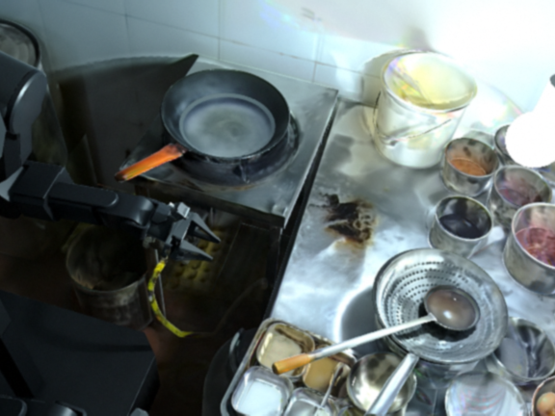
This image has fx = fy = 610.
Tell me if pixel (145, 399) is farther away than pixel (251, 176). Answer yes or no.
yes
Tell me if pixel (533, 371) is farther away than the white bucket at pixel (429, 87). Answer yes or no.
no
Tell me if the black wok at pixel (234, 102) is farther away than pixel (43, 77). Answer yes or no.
yes
